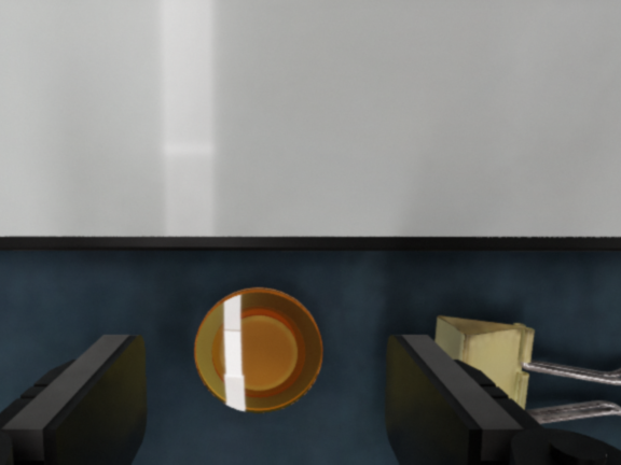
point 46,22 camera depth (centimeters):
9.7
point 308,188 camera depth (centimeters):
10.6
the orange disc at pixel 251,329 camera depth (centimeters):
10.7
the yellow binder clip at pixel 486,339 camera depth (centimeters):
10.6
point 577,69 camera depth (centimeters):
10.9
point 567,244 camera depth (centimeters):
11.3
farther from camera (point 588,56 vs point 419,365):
point 588,56
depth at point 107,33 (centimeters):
9.9
